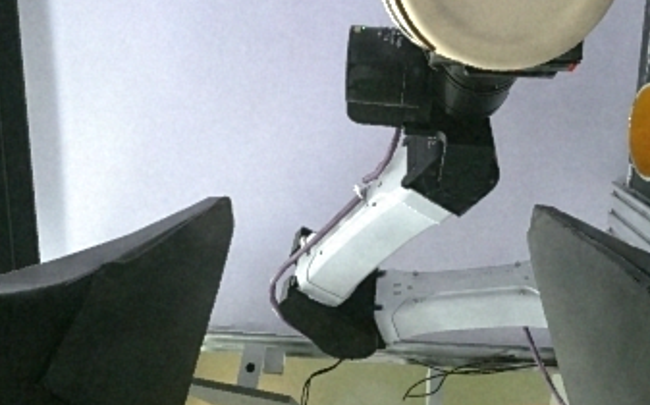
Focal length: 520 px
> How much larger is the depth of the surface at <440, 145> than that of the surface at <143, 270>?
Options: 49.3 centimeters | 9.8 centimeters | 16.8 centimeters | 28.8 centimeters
28.8 centimeters
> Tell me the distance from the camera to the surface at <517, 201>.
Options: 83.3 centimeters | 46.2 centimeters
83.3 centimeters
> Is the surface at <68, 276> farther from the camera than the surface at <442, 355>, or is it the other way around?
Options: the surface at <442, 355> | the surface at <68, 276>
the surface at <442, 355>
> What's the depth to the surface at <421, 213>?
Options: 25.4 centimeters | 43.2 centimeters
43.2 centimeters
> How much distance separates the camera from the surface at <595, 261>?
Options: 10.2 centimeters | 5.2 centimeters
10.2 centimeters
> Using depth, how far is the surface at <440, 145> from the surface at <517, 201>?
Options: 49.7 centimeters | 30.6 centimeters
49.7 centimeters
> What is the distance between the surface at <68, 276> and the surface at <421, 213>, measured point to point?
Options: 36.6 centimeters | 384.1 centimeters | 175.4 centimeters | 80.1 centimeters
36.6 centimeters
